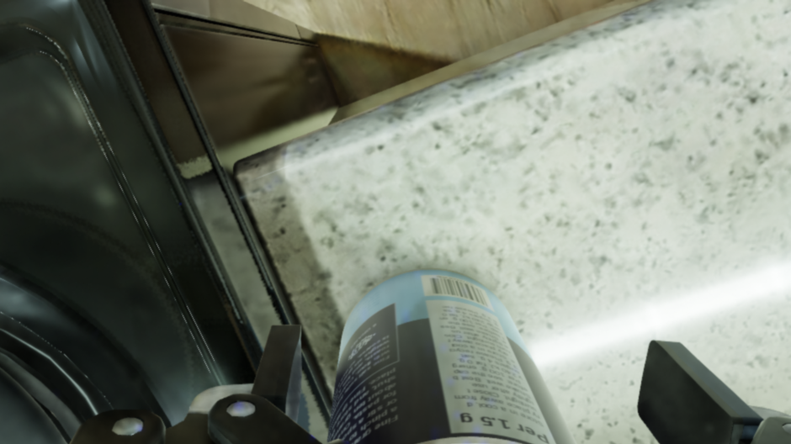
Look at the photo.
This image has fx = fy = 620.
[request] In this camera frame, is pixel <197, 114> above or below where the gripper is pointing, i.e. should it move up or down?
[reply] up
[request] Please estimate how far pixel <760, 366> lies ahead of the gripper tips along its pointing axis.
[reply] roughly 111 mm
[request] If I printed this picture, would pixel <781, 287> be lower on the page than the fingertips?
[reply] no
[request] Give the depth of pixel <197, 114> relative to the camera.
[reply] roughly 246 mm
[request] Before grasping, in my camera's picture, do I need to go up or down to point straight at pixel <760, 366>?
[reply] down
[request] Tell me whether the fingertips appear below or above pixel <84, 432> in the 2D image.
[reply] above
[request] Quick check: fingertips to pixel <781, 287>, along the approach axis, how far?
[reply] roughly 110 mm
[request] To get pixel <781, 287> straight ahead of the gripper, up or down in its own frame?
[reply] down
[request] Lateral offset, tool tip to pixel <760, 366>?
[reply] right: 161 mm
